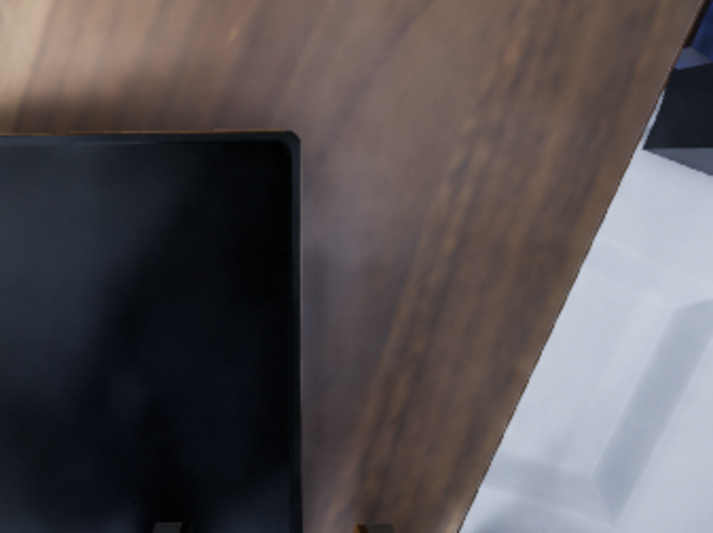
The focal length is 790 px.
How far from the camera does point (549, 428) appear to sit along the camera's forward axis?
2.435 ft

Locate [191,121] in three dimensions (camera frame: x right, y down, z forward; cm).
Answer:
(-3.1, -2.6, 14.5)

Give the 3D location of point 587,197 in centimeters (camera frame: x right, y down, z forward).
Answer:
(4.3, -1.2, 15.7)

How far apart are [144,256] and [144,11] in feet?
0.14

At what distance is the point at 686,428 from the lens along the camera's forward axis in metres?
0.73

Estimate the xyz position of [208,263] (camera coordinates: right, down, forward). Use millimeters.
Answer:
(-28, 0, 146)

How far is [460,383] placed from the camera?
0.521ft

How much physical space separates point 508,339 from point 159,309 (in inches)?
2.69

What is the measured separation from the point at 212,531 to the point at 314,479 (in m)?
0.02

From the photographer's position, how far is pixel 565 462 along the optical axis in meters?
0.75

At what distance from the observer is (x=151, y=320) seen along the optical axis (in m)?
0.15

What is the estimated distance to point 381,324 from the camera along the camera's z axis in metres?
0.15

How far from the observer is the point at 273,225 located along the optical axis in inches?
5.77

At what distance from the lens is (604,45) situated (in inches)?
6.04

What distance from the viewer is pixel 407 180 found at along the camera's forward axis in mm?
152
